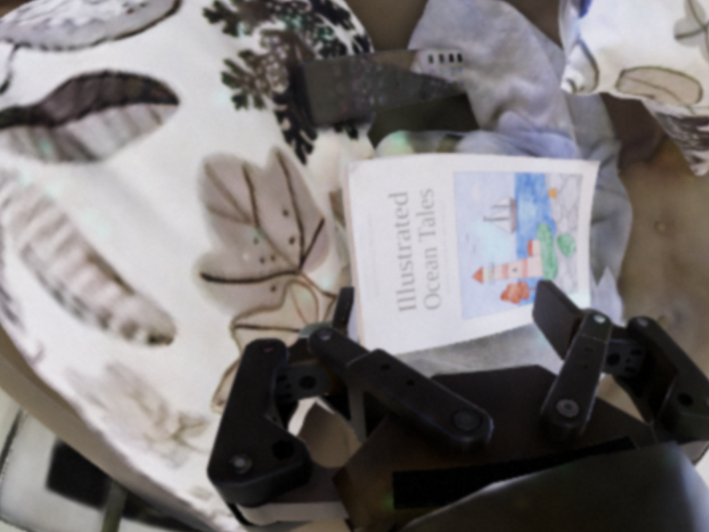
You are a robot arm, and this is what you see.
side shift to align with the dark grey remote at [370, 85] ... left 4 cm
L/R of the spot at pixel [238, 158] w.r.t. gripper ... left
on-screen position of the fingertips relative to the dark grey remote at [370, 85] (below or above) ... below
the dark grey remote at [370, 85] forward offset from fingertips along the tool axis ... 11 cm
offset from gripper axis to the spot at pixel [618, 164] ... right 32 cm; up 6 cm
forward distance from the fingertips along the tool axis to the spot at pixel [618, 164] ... 28 cm
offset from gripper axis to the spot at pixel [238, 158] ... left 10 cm; up 6 cm
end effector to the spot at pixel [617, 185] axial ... 24 cm
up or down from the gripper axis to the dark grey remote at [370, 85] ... up
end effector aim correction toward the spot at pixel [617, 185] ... right 29 cm; up 3 cm
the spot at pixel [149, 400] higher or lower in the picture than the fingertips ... lower
